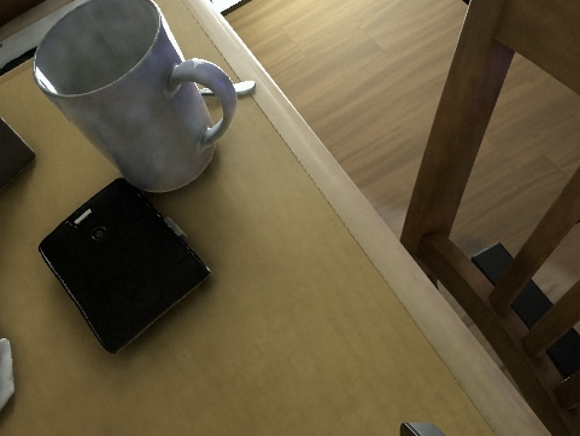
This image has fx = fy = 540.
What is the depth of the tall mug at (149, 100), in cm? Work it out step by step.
Real size ~ 13.9 cm
Opposite edges: (64, 14), (209, 160)
Apparent size = sqrt((209 - 64)**2 + (160 - 14)**2) = 206 px
Depth = focal length * real size / apparent size = 540 * 13.9 / 206 = 36.4 cm
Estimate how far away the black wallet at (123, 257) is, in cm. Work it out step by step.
Real size ~ 8.7 cm
Opposite edges: (72, 301), (171, 219)
Apparent size = sqrt((171 - 72)**2 + (301 - 219)**2) = 129 px
Depth = focal length * real size / apparent size = 540 * 8.7 / 129 = 36.4 cm
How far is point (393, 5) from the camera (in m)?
1.506
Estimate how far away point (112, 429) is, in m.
0.331
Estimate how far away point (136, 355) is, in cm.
35.1
